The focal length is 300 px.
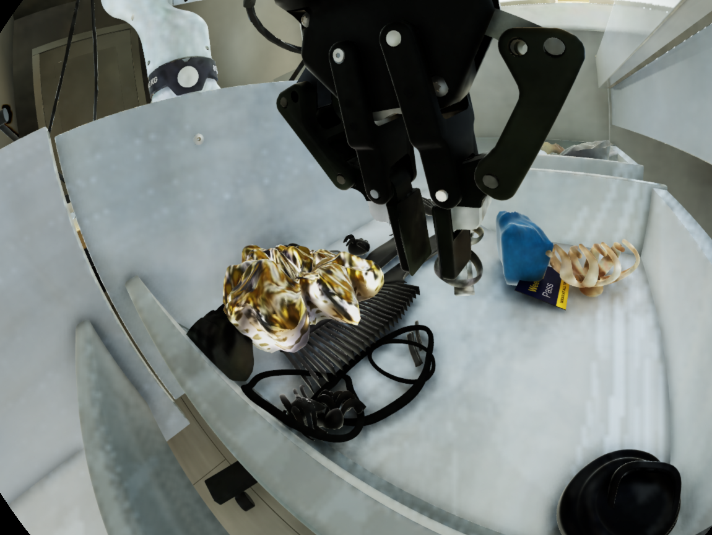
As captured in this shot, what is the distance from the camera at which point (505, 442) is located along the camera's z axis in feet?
0.34

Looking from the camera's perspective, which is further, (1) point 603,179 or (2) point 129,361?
(1) point 603,179

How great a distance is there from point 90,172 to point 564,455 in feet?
1.02

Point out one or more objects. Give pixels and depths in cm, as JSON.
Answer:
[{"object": "black curved band", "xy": [389, 411], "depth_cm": 12.8}, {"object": "brown hair clip", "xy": [568, 268], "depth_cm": 16.0}, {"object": "wide black comb", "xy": [392, 307], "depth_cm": 19.3}]

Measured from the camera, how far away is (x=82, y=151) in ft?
0.44

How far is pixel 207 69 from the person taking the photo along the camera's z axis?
0.34m

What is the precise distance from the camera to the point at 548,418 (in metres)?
0.10

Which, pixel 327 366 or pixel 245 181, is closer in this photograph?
pixel 327 366

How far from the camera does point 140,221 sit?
0.591 ft

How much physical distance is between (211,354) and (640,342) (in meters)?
0.25

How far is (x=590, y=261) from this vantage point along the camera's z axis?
156 mm

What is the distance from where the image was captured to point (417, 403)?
134 millimetres

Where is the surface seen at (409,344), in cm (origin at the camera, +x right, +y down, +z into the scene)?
(3.1, 4.6, 17.0)

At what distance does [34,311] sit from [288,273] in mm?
171

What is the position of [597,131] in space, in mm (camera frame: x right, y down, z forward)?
(514, -291, 442)

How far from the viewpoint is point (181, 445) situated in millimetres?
740

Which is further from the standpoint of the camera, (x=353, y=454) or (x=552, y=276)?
(x=552, y=276)

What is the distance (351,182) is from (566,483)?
0.521ft
